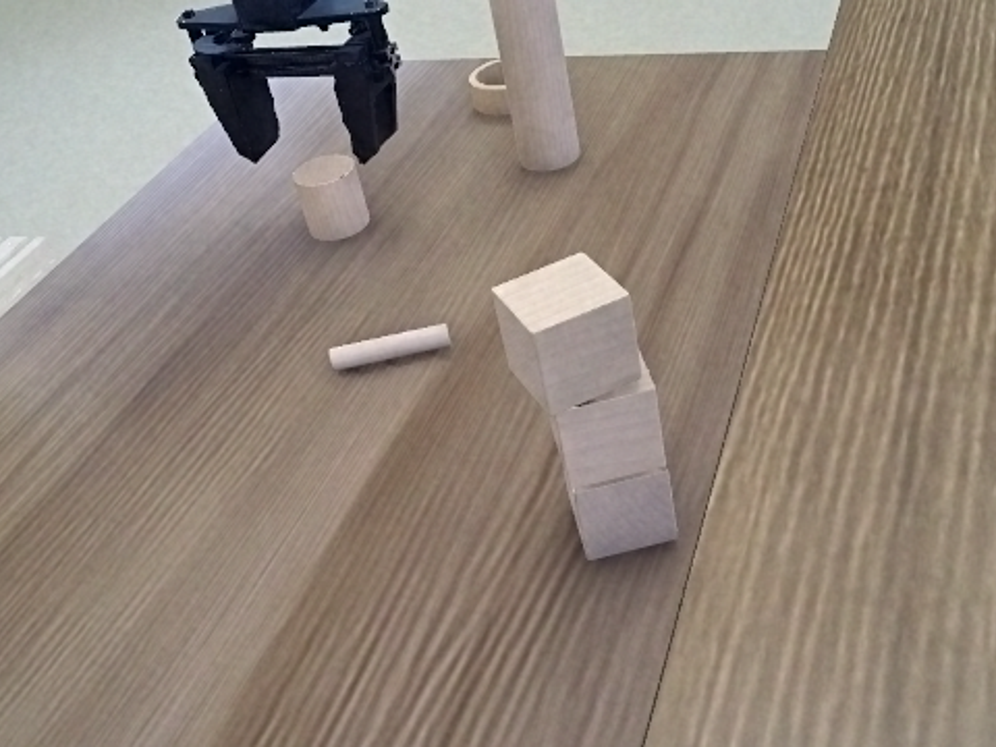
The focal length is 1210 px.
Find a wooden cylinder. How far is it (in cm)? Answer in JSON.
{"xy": [337, 206], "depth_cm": 55.3}
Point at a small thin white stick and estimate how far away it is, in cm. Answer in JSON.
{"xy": [376, 349], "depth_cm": 47.3}
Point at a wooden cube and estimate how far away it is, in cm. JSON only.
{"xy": [606, 513], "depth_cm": 36.3}
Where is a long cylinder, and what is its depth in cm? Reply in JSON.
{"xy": [542, 148], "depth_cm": 57.4}
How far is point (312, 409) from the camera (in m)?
0.462
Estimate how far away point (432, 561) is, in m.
0.386
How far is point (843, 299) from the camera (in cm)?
23.2
